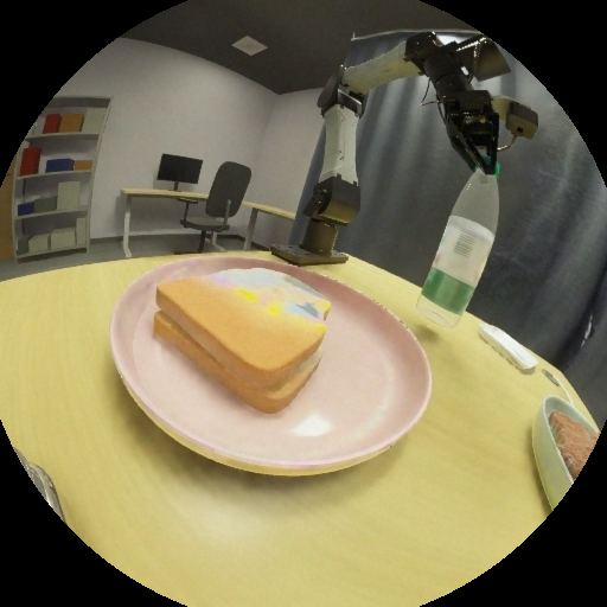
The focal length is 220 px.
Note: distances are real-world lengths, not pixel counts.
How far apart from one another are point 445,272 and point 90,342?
0.32 meters

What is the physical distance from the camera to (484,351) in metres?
0.26

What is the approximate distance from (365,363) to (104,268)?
0.901ft

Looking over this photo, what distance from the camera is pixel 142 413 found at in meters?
0.07

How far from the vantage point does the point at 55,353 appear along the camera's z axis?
0.07 m

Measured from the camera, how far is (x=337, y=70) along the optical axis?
0.29 metres

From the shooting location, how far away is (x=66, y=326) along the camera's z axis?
90 millimetres

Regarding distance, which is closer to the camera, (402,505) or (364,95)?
(402,505)

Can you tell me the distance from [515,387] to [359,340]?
0.24 m

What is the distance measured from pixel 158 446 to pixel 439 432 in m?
0.16

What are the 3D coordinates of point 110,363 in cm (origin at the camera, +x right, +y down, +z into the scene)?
(-10.7, 3.3, 8.9)

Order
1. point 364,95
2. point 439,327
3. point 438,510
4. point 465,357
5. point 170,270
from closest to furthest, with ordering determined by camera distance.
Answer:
1. point 438,510
2. point 170,270
3. point 465,357
4. point 439,327
5. point 364,95

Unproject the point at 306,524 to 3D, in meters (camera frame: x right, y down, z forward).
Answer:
(0.001, 0.082, 0.054)

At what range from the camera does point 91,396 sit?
0.07 metres

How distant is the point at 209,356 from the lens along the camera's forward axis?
10.2 cm

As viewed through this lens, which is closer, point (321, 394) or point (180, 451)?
point (180, 451)

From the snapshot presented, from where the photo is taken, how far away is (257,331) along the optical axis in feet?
0.36
